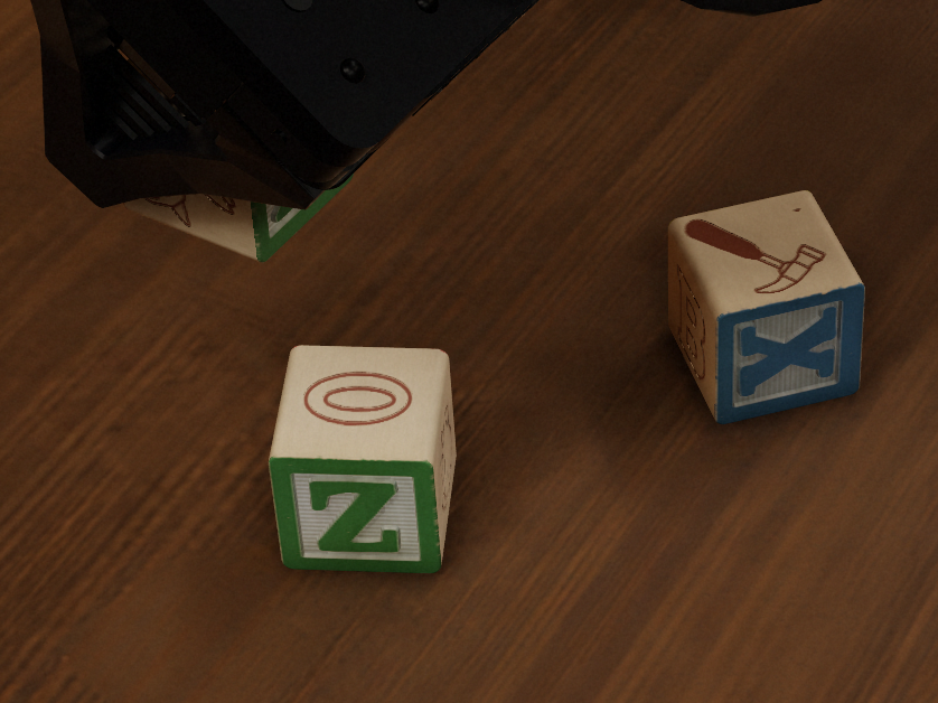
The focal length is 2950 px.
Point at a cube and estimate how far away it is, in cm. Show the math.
Pixel: (334, 477)
Edges: (359, 570), (365, 347)
Apparent span = sqrt((365 - 359)^2 + (570 - 347)^2) = 223 px
True span ≈ 4.2 cm
Depth = focal length * true span / apparent span = 2950 * 4.2 / 223 = 55.6 cm
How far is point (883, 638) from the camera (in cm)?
53.8
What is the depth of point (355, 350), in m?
0.552
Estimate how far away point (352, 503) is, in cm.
54.0
